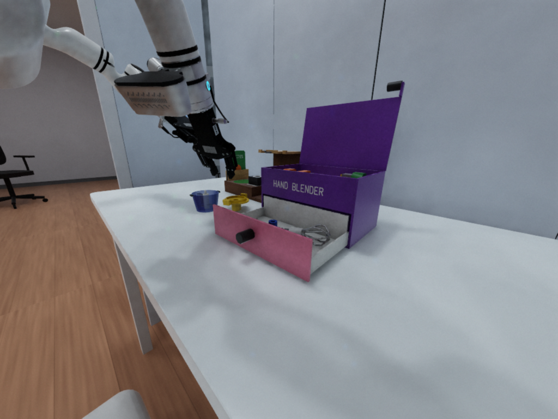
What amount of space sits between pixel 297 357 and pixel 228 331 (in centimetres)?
6.8

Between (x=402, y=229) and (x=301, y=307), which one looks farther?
(x=402, y=229)

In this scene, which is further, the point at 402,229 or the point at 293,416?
the point at 402,229

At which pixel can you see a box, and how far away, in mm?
(335, 142), 478 mm

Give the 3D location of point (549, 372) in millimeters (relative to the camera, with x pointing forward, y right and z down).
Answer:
(162, 214, 129)

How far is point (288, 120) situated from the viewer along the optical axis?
0.794m

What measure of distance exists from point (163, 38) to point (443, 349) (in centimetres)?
46.6

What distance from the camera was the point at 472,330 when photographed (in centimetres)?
19.8

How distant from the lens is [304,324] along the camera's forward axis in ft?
0.663

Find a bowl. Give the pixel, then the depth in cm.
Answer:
[207,204], 51.5 cm

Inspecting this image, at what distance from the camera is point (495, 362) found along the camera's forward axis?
0.555 ft

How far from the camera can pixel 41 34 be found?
0.145 m

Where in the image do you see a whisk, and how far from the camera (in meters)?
(302,232), 0.360 meters

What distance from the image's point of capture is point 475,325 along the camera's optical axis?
0.203 m

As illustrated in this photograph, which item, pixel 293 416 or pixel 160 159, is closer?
pixel 293 416

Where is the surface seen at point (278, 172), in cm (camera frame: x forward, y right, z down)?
(41.8, -0.1, -7.5)

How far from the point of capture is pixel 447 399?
144 mm

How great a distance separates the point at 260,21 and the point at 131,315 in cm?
154.2

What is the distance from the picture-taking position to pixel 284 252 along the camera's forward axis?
0.277m

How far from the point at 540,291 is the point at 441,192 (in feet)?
1.028

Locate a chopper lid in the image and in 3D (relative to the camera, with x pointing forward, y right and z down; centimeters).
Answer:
[226, 201], at (49.9, -12.7, -1.9)
